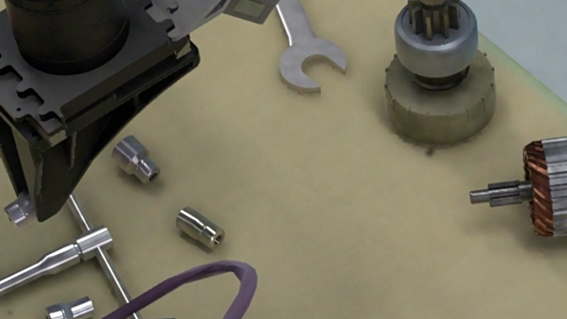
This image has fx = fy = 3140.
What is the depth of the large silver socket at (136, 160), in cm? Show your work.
True size ≈ 2.8 cm
Edge pixels: (118, 142), (155, 179)
Size in pixels = √((155 - 118)² + (179 - 142)²) = 52 px
Depth = focal length × true size / size in pixels = 3140 × 2.8 / 52 = 169.1 cm
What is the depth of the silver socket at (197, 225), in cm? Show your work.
True size ≈ 2.8 cm
Edge pixels: (179, 213), (222, 242)
Size in pixels = √((222 - 179)² + (242 - 213)²) = 52 px
Depth = focal length × true size / size in pixels = 3140 × 2.8 / 52 = 169.1 cm
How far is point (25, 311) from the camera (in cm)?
165.1
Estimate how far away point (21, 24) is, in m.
1.53
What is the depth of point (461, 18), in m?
1.69
